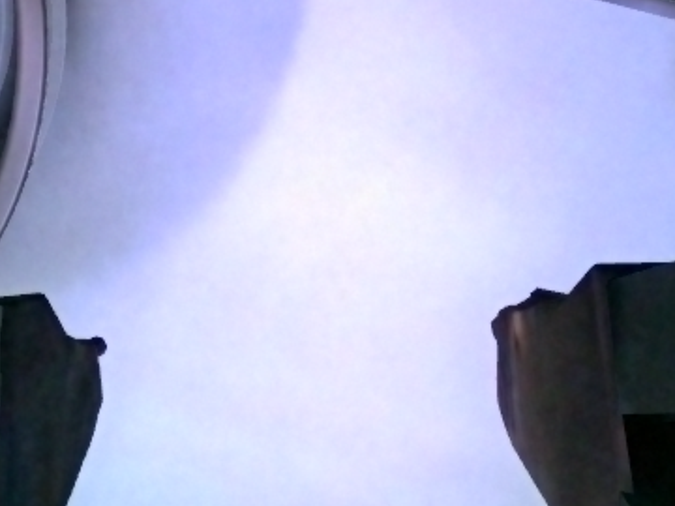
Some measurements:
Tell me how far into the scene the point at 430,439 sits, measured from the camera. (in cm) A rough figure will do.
25 cm

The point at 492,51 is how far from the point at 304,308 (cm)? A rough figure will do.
6 cm

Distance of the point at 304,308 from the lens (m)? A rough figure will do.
0.24 m

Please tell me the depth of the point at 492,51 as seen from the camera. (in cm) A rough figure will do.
23 cm

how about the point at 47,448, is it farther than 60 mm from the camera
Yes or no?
yes

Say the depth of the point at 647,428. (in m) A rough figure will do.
0.11 m

